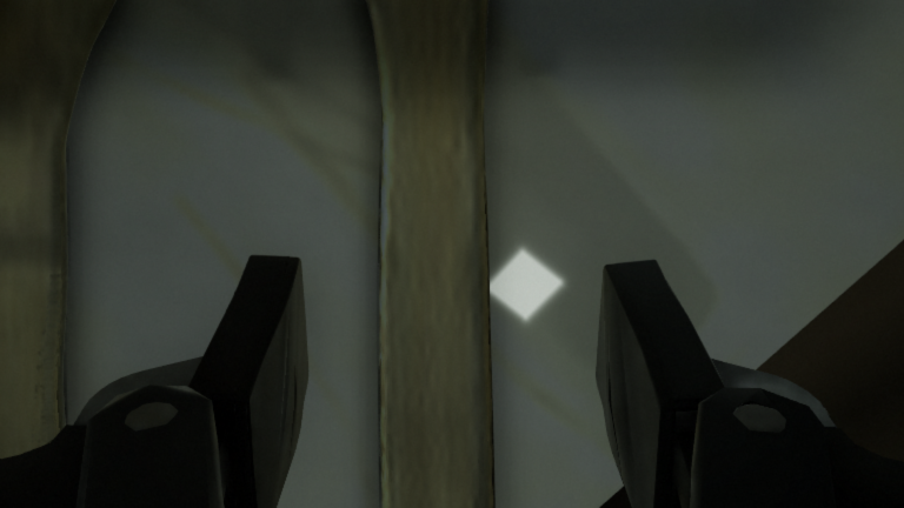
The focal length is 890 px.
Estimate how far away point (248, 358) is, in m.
0.100
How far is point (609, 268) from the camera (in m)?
0.124
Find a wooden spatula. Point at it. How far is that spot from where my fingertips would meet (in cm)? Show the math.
Where the fingertips would meet: pixel (453, 310), depth ≈ 13.2 cm
Wooden spatula: pixel (447, 433), depth ≈ 20.1 cm
Ahead = object depth − fingertip depth = 20.1 − 13.2 = 6.9 cm
Right of the fingertips ≈ -0.1 cm
Down from the fingertips ≈ 3.2 cm
Distance = √(ahead² + right² + down²) = √(6.9² + (-0.1)² + 3.2²) = 7.6 cm
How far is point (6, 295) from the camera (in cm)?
18.1
